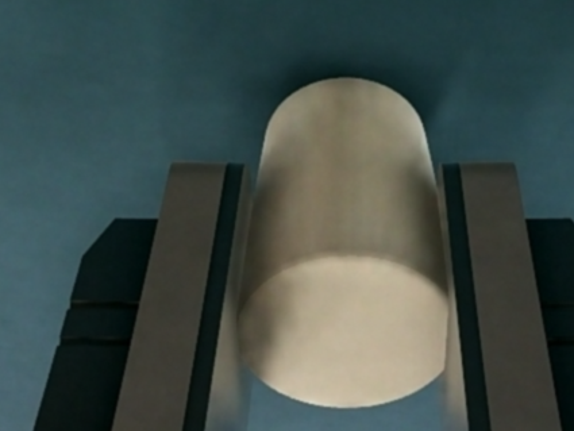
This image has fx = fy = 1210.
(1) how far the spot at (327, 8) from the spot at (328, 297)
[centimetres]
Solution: 3.2
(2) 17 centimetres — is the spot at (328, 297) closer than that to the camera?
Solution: Yes
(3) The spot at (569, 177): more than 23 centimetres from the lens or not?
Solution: No
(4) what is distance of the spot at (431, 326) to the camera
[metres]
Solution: 0.104
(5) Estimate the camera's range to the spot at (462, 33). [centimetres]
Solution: 12.0
